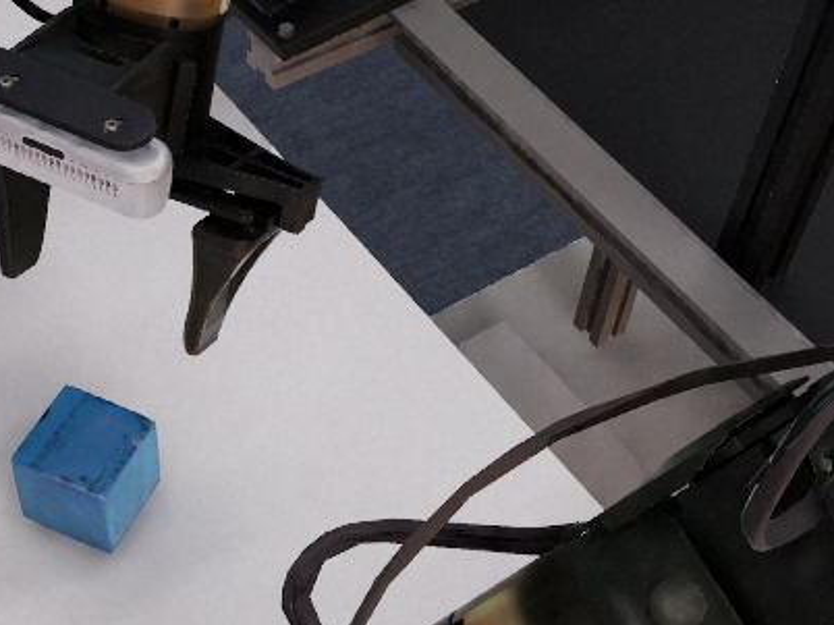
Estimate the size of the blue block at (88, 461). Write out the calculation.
Real span ~ 6.9 cm
Edge pixels: (57, 531), (115, 403)
Apparent span = sqrt((115 - 57)**2 + (531 - 403)**2) = 141 px
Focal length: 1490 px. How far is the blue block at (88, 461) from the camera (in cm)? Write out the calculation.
Distance = focal length * real span / apparent span = 1490 * 6.9 / 141 = 72.9 cm
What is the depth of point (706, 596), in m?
0.367
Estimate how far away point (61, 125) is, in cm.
53.4
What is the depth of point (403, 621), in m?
0.708
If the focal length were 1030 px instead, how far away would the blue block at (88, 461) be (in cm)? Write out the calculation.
Distance = focal length * real span / apparent span = 1030 * 6.9 / 141 = 50.4 cm
